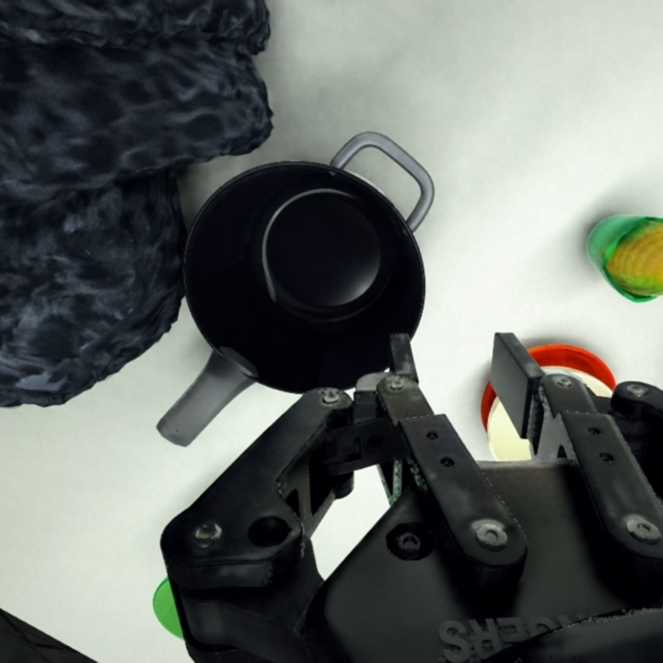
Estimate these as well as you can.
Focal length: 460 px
Tool frame: the spot at pixel [186, 180]'s up/down offset from the tool axis?
Answer: up: 5 cm
I need to line up with the black saucepan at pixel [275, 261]. How far sideways?
Answer: left: 9 cm
As the gripper's camera sees it, which way, up or down, to aim at the spot at pixel [165, 394]?
Answer: down
Approach-axis distance from fingertips to the black saucepan, please.
Answer: roughly 14 cm
how far forward must the claw go to be level with the spot at pixel [165, 394]
Answer: roughly 15 cm
State whether the spot at pixel [165, 394] appears left or right of the gripper.
Answer: left
